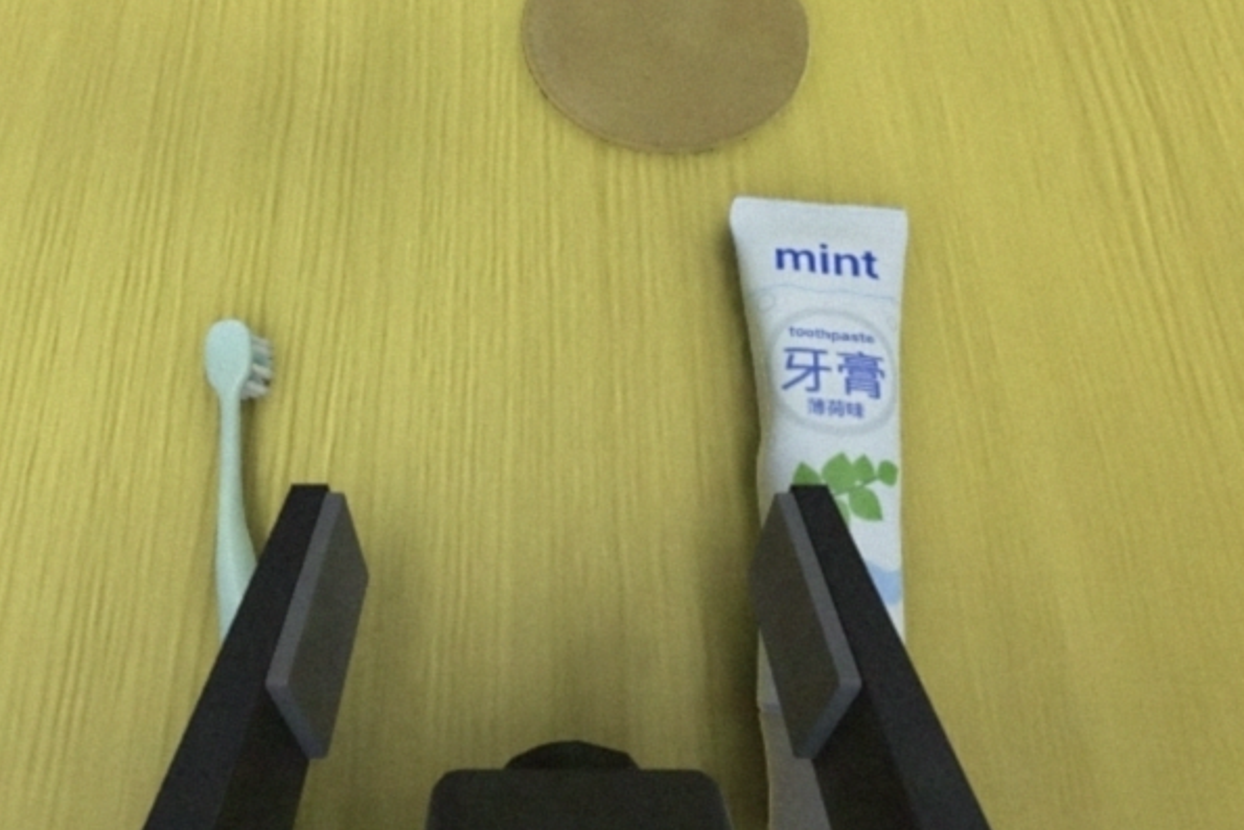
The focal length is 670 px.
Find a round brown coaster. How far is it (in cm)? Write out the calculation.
Position in the image: (634, 40)
Endpoints: (520, 36), (811, 36)
Size in pixels = 811 − 520 = 291 px
Real size ≈ 10.0 cm
Depth = focal length × real size / size in pixels = 670 × 10.0 / 291 = 23.0 cm
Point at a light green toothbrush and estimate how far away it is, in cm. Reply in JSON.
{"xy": [231, 352], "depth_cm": 18.4}
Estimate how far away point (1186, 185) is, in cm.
21.9
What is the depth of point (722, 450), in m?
0.193
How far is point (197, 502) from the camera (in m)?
0.188
